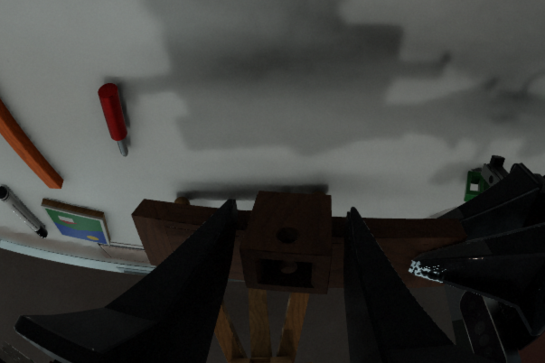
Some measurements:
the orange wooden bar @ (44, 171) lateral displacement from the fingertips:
8.7 in to the left
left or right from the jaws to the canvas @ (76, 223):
Left
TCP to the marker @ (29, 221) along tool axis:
2.7 in
